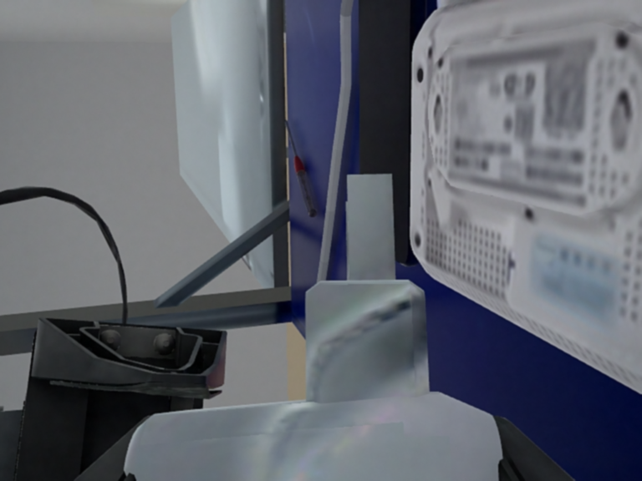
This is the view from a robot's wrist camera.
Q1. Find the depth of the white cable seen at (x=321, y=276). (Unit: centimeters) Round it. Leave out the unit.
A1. 56

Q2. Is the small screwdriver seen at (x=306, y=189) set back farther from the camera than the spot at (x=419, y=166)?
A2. yes

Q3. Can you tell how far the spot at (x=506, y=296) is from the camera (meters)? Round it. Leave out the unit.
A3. 0.23

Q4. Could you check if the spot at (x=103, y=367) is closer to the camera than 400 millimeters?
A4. yes

